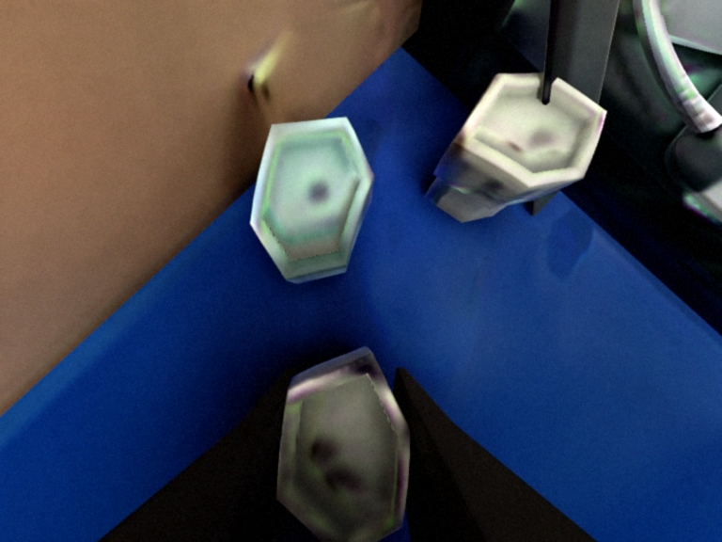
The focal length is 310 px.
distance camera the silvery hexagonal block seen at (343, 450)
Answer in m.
0.085 meters
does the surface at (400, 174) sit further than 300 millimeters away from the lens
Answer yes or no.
No
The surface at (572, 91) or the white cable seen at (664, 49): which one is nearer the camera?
The surface at (572, 91)
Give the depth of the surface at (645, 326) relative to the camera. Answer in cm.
14.8 centimeters
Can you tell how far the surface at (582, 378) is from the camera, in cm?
14.3 centimeters
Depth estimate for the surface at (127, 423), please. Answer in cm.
13.1 centimeters
